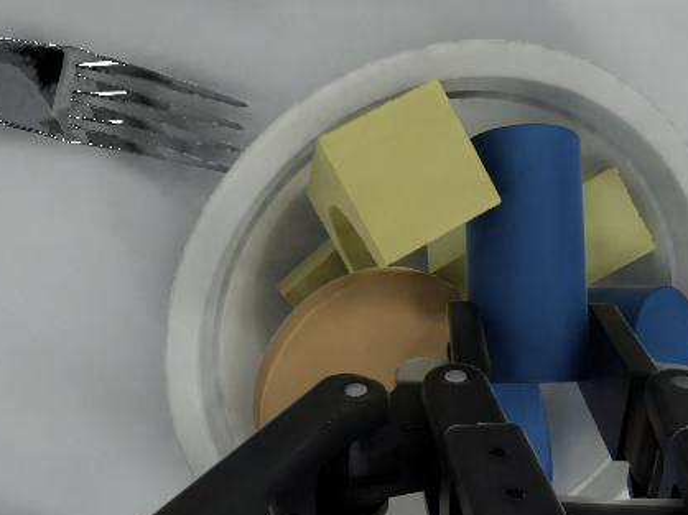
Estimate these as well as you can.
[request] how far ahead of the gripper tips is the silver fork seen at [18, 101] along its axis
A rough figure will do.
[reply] 3 centimeters.
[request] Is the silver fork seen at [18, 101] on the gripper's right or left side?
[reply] Left.
